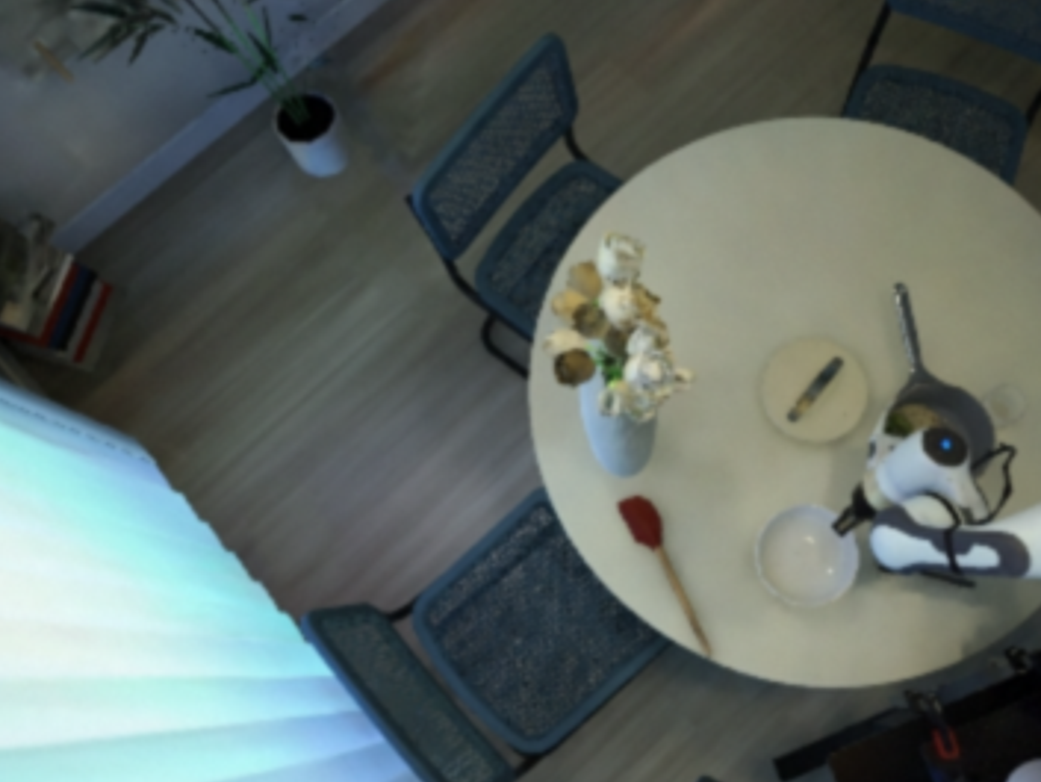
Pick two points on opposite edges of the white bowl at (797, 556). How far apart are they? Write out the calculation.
Physical size ~ 18.1 cm
Edge pixels: (754, 554), (858, 554)
Size in the image = 858 - 754 = 104 px
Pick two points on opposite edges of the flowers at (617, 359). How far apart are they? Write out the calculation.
Physical size ~ 21.5 cm
Edge pixels: (580, 262), (642, 421)
Size in the image = sqrt((642 - 580)**2 + (421 - 262)**2) = 171 px
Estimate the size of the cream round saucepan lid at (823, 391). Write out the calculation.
Physical size ~ 20.0 cm
Edge pixels: (760, 391), (866, 391)
Size in the image = 866 - 760 = 106 px
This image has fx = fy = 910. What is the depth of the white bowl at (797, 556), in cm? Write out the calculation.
Distance = focal length * physical size / size in the image = 910 * 18.1 / 104 = 158.4 cm
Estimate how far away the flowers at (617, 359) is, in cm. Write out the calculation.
Distance = focal length * physical size / size in the image = 910 * 21.5 / 171 = 114.4 cm
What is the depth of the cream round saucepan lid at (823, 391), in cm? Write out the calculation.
Distance = focal length * physical size / size in the image = 910 * 20.0 / 106 = 171.7 cm
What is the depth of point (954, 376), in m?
1.749
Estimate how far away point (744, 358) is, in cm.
175.2
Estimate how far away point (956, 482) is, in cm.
128.4
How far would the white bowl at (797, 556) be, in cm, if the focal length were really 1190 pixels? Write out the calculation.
Distance = focal length * physical size / size in the image = 1190 * 18.1 / 104 = 207.1 cm
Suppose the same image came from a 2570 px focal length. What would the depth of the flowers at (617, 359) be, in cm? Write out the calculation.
Distance = focal length * physical size / size in the image = 2570 * 21.5 / 171 = 323.1 cm
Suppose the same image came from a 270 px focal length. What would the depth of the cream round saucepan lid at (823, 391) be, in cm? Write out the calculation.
Distance = focal length * physical size / size in the image = 270 * 20.0 / 106 = 50.9 cm
